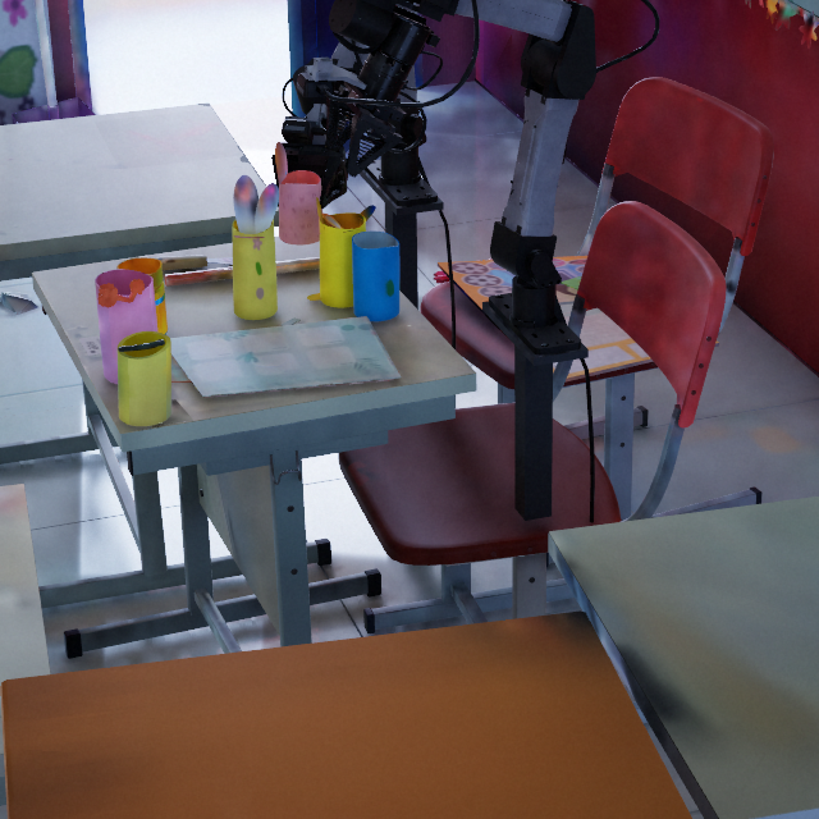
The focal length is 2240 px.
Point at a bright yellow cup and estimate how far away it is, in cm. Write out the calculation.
Position in the image: (334, 293)
Endpoints: (331, 306), (344, 212)
Span in the image = √((344 − 331)² + (306 − 212)²) = 95 px
Actual span ≈ 13.9 cm
Distance from the camera = focal length × actual span / span in the image = 2240 × 13.9 / 95 = 327.7 cm
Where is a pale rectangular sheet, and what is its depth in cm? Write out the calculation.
Position in the image: (346, 355)
Endpoints: (180, 366), (385, 347)
Span in the image = √((385 − 180)² + (366 − 347)²) = 206 px
Actual span ≈ 28.4 cm
Distance from the camera = focal length × actual span / span in the image = 2240 × 28.4 / 206 = 308.8 cm
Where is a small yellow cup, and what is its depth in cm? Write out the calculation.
Position in the image: (146, 393)
Endpoints: (144, 331), (144, 426)
Span in the image = 426 − 331 = 95 px
Actual span ≈ 12.4 cm
Distance from the camera = focal length × actual span / span in the image = 2240 × 12.4 / 95 = 292.4 cm
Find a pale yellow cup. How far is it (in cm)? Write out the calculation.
Position in the image: (246, 265)
Endpoints: (255, 188), (255, 319)
Span in the image = 319 − 188 = 131 px
Actual span ≈ 19.2 cm
Distance from the camera = focal length × actual span / span in the image = 2240 × 19.2 / 131 = 328.3 cm
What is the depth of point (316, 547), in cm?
392.5
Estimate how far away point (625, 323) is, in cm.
350.7
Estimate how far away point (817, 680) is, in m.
2.35
